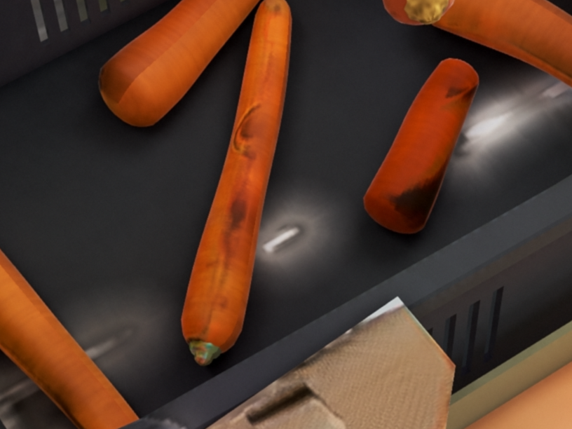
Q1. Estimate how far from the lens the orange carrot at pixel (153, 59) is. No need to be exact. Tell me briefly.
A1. The depth is 121 centimeters.

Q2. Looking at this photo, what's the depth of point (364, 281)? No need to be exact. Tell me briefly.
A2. Depth: 118 centimeters.

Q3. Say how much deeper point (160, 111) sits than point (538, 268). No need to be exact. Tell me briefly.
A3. Point (160, 111) is farther by 22 centimeters.

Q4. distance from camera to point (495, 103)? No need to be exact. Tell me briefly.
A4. Around 124 centimeters.

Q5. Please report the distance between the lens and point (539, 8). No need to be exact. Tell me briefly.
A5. Maybe 122 centimeters.

